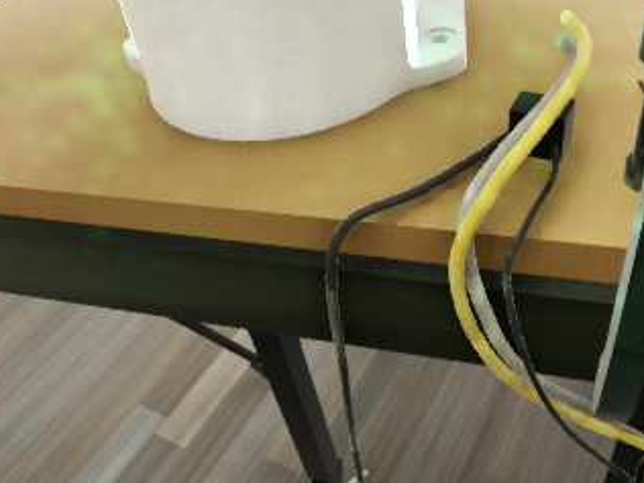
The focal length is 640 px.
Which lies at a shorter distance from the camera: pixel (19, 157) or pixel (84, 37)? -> pixel (19, 157)
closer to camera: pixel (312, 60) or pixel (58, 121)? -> pixel (312, 60)
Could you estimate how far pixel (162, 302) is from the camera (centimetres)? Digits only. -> 31.6
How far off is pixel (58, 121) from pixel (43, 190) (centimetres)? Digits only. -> 5.6
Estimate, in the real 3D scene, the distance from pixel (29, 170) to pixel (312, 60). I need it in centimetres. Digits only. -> 14.0
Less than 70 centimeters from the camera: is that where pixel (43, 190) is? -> yep
